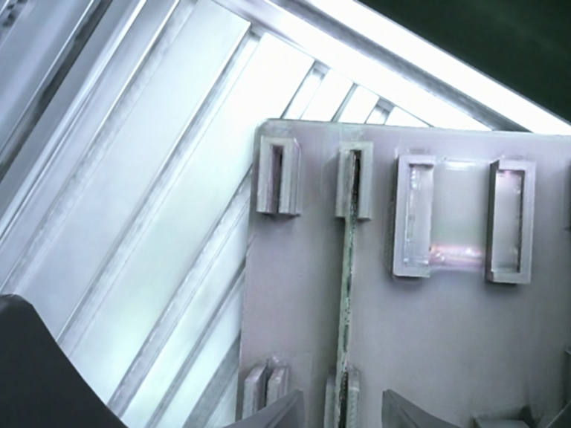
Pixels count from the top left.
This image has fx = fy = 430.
(1) Calculate the end-effector-frame translation, excluding approach, that aligns the gripper with the point at (347, 69).
Solution: Just 2 millimeters to the right and 69 millimeters up.
(2) left/right distance from the fingertips to the point at (132, 367)
Solution: It's 112 millimeters to the left.
(3) gripper pushed 24 millimeters where it points... still short of the ram stick at pixel (340, 374)? Answer yes or no.
Solution: Yes.
(4) Tell me whether the jaws would still fall short of the point at (347, 69) once pushed 70 millimeters along their axis. Answer yes or no.
Solution: Yes.
